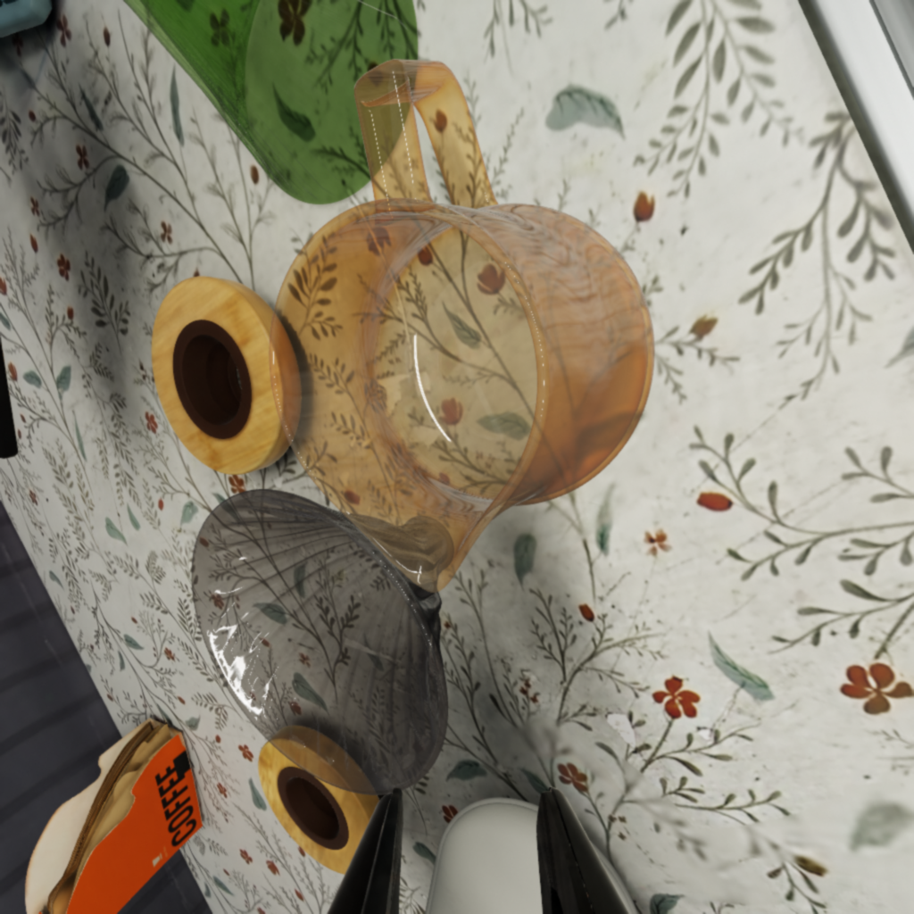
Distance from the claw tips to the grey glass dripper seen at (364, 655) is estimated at 0.103 meters.
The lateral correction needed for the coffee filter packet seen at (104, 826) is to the left.
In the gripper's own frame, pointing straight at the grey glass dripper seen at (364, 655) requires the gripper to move down.
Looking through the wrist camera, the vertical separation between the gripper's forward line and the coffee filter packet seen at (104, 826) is 0.293 meters down.
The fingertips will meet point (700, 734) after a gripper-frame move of 0.099 meters right, 0.066 meters down and 0.071 meters forward.
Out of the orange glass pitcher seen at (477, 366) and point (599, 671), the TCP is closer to point (599, 671).
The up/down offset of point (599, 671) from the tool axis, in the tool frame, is 0.052 meters down.
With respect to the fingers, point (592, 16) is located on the right.
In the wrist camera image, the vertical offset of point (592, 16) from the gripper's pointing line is 0.190 meters up.
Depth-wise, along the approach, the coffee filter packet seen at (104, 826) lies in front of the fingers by 0.176 meters.
